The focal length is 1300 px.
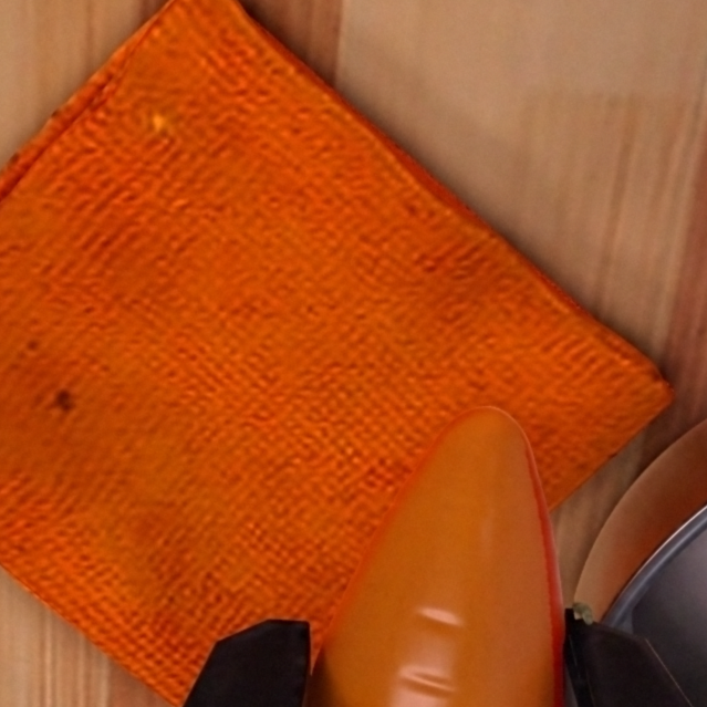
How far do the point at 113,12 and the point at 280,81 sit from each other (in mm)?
29

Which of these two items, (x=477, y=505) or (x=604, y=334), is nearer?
(x=477, y=505)

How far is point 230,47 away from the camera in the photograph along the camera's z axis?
0.635 feet

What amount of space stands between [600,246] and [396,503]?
7.9cm

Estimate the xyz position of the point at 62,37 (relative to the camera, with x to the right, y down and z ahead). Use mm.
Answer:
(-45, -48, 202)

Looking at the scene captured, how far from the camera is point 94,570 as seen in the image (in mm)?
219

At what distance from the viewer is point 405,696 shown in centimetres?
14.4

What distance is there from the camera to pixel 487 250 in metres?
0.204

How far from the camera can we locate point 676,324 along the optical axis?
0.221m

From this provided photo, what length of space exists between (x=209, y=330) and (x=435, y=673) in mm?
81

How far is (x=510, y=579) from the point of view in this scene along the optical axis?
0.147 meters

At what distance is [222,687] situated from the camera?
0.146 meters

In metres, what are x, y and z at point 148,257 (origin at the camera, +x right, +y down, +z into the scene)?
(-0.032, -0.015, 0.204)

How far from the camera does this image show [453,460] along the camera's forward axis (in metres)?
0.151

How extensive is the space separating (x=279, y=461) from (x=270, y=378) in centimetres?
1.5

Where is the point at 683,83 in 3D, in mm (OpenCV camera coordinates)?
(52, -43, 207)

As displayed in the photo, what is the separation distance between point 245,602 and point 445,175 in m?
0.081

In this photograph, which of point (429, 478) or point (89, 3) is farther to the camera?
point (89, 3)

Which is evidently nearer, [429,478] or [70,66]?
[429,478]

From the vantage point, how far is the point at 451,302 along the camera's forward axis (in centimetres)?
20.7

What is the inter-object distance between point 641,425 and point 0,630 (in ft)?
0.397
